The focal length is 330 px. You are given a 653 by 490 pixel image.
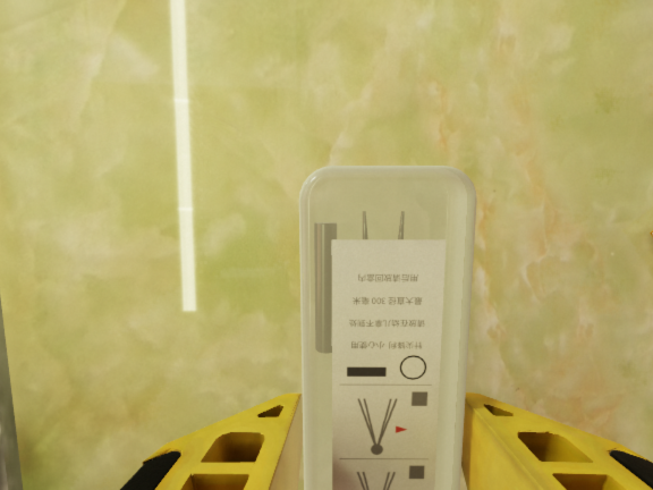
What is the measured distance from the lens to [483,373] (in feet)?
0.58

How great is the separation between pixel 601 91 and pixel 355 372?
187 mm

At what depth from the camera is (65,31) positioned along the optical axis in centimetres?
15.8

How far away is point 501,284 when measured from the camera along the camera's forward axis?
0.560 feet

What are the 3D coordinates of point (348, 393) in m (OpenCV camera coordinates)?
(0.006, 0.036, 0.080)

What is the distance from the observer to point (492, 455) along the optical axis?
0.07 m

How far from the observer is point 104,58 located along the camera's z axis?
159mm

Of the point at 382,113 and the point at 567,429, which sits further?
the point at 382,113

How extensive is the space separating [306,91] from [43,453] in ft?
0.77

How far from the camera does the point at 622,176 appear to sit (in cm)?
16.3

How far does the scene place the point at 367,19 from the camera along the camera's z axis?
0.16m

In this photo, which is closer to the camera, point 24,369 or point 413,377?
point 413,377

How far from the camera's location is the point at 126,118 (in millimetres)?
163

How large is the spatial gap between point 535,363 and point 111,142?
248 millimetres

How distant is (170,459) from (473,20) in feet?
0.66

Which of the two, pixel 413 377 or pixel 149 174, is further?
pixel 149 174

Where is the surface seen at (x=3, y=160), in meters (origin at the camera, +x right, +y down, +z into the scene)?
(-0.153, -0.041, 0.166)
